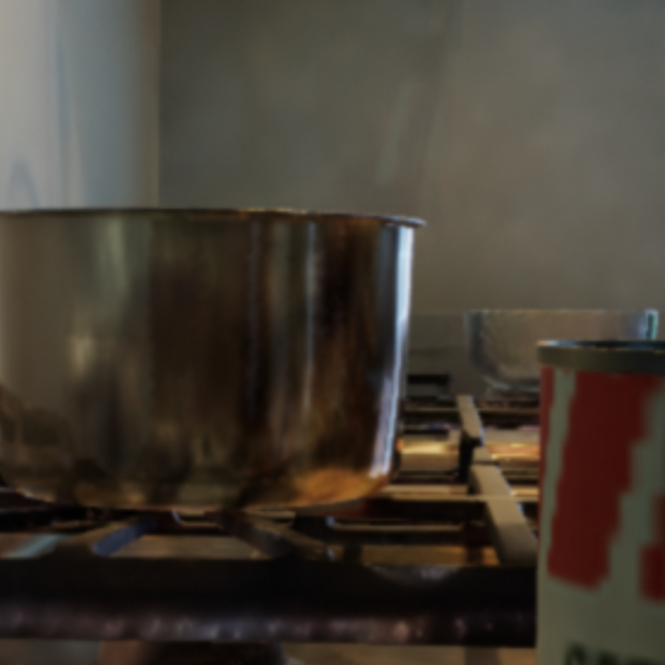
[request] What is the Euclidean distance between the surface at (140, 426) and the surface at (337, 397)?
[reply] ~69 millimeters
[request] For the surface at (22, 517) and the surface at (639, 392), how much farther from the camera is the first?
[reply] ~343 millimeters
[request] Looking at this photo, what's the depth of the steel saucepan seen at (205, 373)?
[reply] ~568 millimeters
